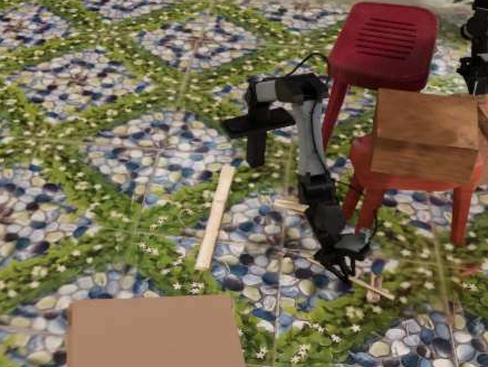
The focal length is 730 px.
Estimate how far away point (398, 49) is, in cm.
216.5
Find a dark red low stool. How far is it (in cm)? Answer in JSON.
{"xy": [357, 50], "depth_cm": 216.9}
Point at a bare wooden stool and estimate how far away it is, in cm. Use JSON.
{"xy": [103, 339], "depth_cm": 114.3}
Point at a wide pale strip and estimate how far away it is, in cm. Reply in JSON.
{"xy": [218, 207], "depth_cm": 206.9}
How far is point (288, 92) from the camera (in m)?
1.756
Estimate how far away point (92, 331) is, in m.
1.157
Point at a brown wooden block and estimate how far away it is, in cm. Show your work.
Position in the image: (447, 142)
Edges: (371, 130), (478, 143)
Span in the image = sqrt((478 - 371)^2 + (143 - 130)^2) = 108 px
Actual span: about 24.7 cm
Depth = focal length * actual span / span in the image = 730 * 24.7 / 108 = 167.0 cm
